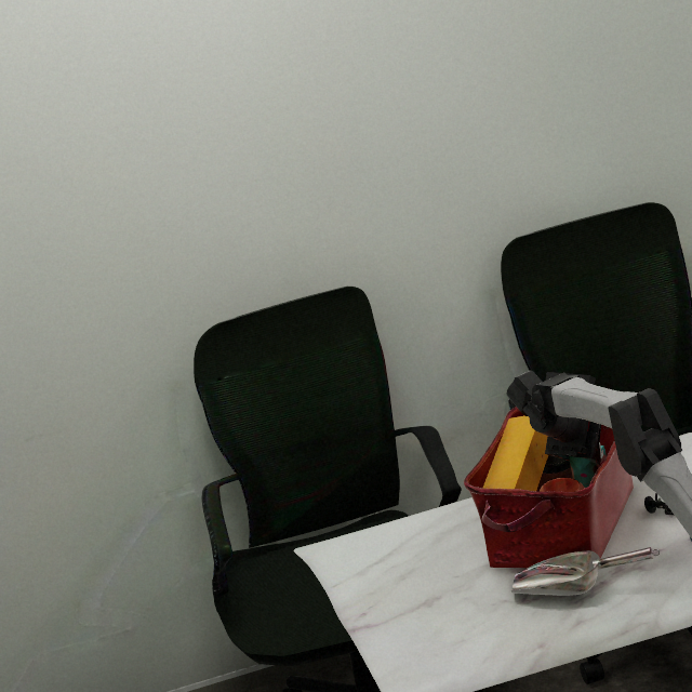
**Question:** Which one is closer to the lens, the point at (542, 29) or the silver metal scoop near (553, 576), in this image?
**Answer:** Pretty sure it's the silver metal scoop near (553, 576).

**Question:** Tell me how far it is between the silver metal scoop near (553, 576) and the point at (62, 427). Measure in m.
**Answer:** approx 1.37 m

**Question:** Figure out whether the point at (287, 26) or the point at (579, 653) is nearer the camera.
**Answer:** The point at (579, 653) is the nearer one.

